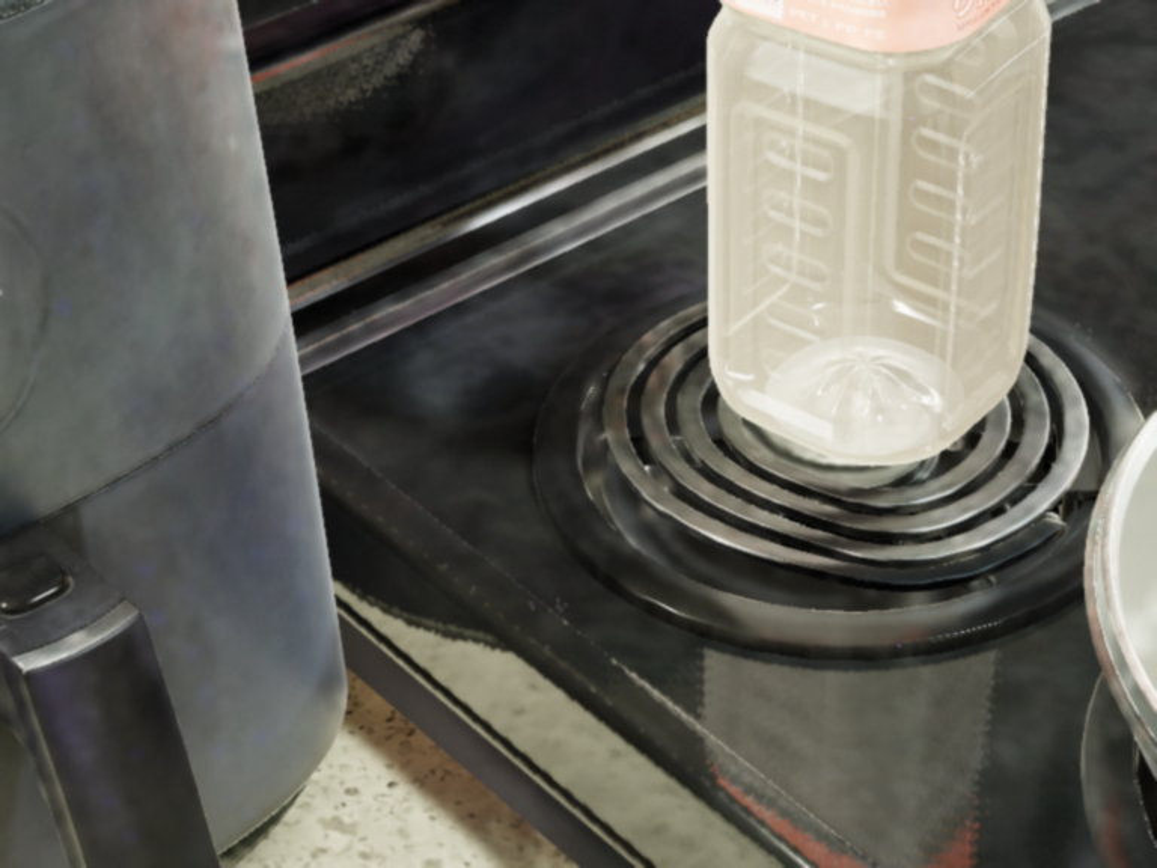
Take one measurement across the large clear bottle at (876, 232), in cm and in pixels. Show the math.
Actual span ≈ 9.6 cm
Edges: (708, 232), (1037, 232)
Span in the image = 1037 − 708 = 329 px
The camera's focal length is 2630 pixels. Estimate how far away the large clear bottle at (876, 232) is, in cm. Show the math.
Depth = focal length × actual span ÷ span in the image = 2630 × 9.6 ÷ 329 = 76.7 cm
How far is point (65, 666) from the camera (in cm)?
59.0
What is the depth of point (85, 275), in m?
0.609
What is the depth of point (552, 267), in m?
0.899
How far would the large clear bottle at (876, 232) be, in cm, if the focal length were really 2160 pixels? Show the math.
Depth = focal length × actual span ÷ span in the image = 2160 × 9.6 ÷ 329 = 63.0 cm
